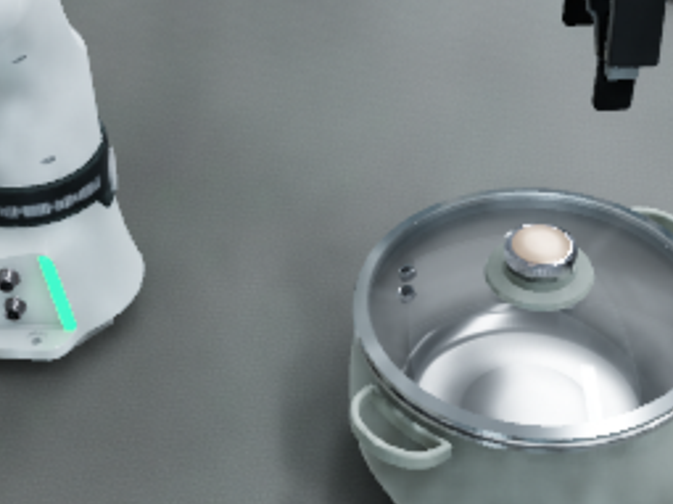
Distance from camera to the spot at pixel (191, 14) minus distance to the spot at pixel (22, 241): what is it? Round it.
Answer: around 46 cm
Distance, the clear glass pot lid at (518, 307) to the light green pot at (634, 492)? Round it.
Answer: around 14 cm
how far past the clear glass pot lid at (518, 307) is the spot at pixel (151, 212), depth-wise
Round it.
Answer: around 36 cm
Need the closer of the spot at pixel (500, 14) and the light green pot at (634, 492) to the camera.
Answer: the light green pot at (634, 492)
From this vantage point, how far off is the spot at pixel (233, 497)? Round it.
Answer: around 101 cm
Find the real distance, not the image one, between the spot at pixel (22, 241) and the spot at pixel (114, 494). Round it.
Answer: around 20 cm
From where this photo was taken, how far away is the spot at pixel (114, 494)? Round it.
Answer: around 101 cm
From the viewpoint of this shot, is the spot at pixel (83, 368) under 230 cm away? Write 1 for yes and 0 for no.
Answer: 1
